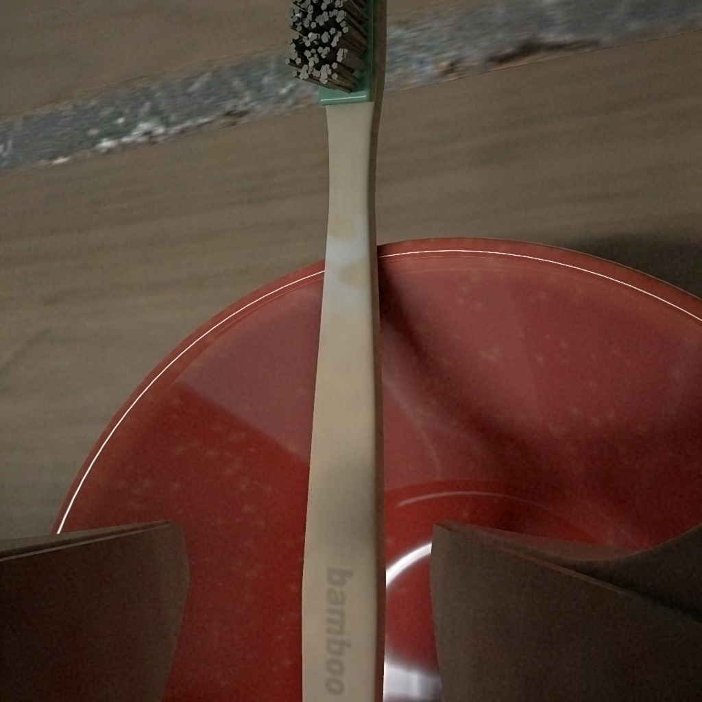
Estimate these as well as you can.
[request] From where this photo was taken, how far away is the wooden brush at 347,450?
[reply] Roughly 13.9 cm.
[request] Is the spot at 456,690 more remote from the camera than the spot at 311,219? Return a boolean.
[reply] False
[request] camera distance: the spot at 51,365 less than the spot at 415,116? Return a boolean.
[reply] False
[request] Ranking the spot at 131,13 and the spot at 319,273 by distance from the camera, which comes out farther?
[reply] The spot at 131,13 is deeper.
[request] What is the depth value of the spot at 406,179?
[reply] Around 20.3 cm.
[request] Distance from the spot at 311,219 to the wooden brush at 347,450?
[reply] 9.2 cm
